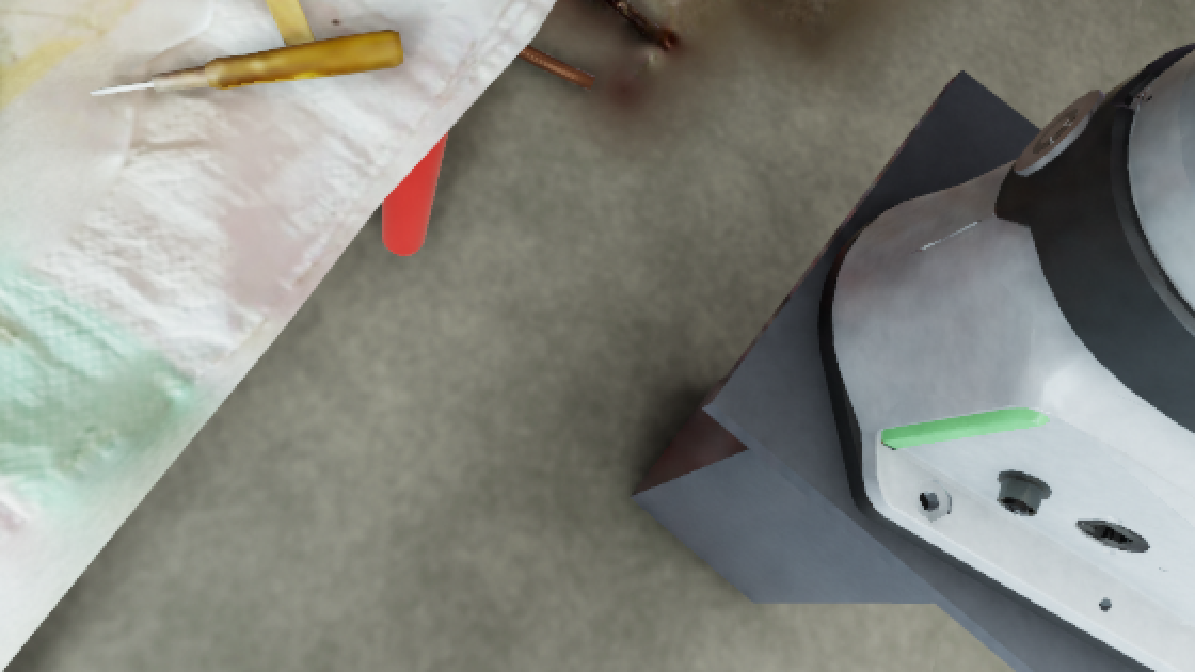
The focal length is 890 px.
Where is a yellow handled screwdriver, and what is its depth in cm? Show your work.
Pixel: (385, 50)
Opposite edges: (94, 91), (403, 46)
Size in pixels = √((403 − 94)² + (91 − 46)²) = 312 px
Real size ≈ 13.2 cm
Distance from the camera = focal length × real size / size in pixels = 890 × 13.2 / 312 = 37.7 cm
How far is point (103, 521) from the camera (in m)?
0.330
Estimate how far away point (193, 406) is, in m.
0.348
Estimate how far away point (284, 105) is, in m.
0.395
